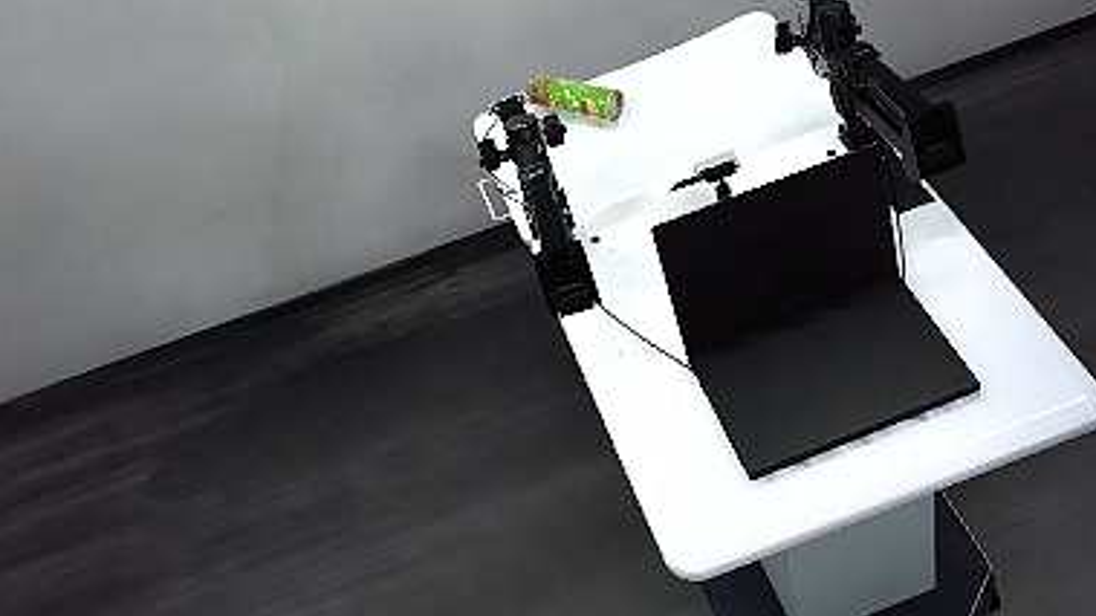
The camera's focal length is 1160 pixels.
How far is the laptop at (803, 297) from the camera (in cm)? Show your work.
Actual size ≈ 41.0 cm
Edges: (759, 185), (860, 439)
Apparent size = √((860 − 759)² + (439 − 185)²) = 273 px
Distance = focal length × actual size / apparent size = 1160 × 41.0 / 273 = 174.2 cm
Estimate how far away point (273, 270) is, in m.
3.153
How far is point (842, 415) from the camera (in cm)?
175.5
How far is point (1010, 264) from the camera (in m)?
2.875
